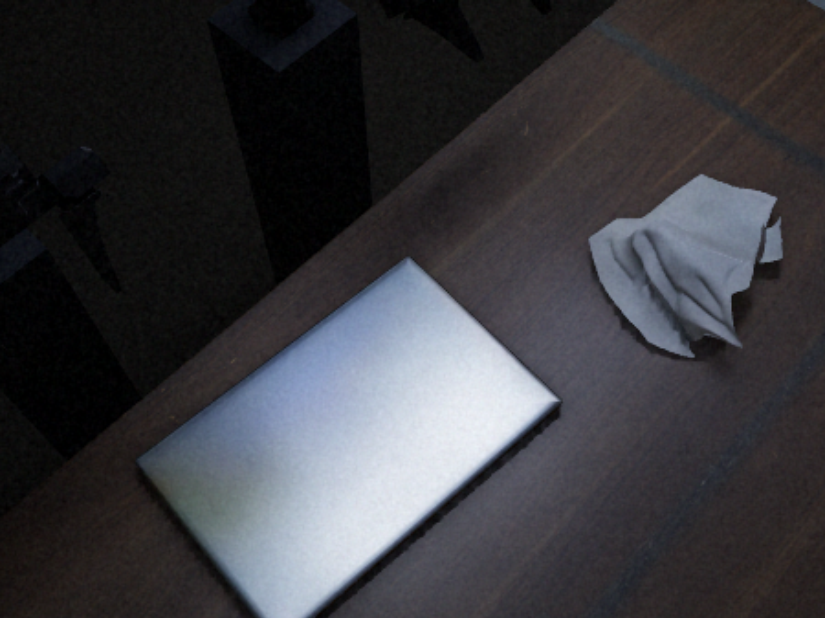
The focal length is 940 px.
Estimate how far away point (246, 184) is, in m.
2.185
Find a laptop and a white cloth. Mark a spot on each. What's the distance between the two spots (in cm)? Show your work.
Laptop: at (351, 417), depth ≈ 93.1 cm
White cloth: at (712, 252), depth ≈ 95.0 cm
Difference in the image plane ≈ 40.1 cm
Depth difference = 95.0 − 93.1 = 1.9 cm
Straight-line distance = √(difference in the image plane² + depth difference²) = √(40.1² + 1.9²) = 40.1 cm
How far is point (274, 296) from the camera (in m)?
1.022
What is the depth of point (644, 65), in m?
1.164
